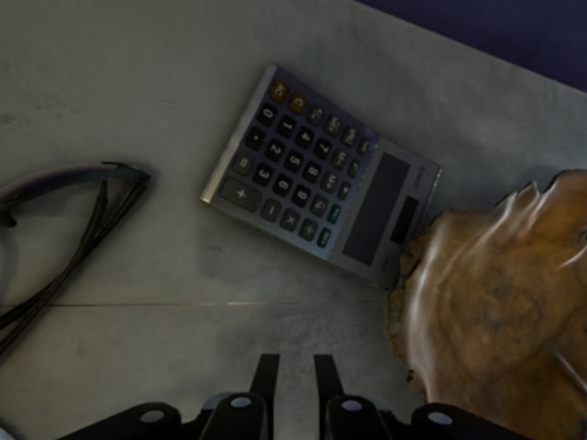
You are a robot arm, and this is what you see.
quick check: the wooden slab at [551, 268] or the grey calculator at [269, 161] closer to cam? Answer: The grey calculator
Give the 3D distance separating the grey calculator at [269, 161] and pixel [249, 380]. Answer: 0.141 m
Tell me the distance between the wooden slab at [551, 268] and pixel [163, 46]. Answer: 0.354 m
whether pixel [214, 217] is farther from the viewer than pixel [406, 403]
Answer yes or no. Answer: No
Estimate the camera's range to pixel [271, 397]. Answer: 0.078 m
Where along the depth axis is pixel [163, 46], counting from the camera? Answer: 0.193 m
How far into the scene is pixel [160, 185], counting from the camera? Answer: 0.186 m
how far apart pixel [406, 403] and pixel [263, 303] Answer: 0.147 m
